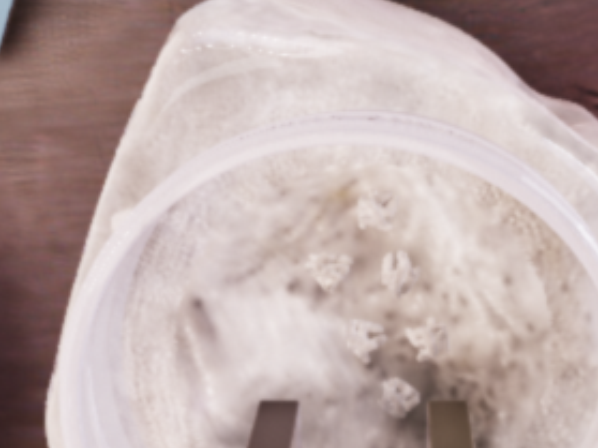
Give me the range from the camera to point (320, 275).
Point (320, 275) sits about 20.5 cm away.
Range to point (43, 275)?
I'd say 33.4 cm.
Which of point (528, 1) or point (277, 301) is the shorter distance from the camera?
Point (277, 301) is nearer.
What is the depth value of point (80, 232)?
About 33.0 cm.
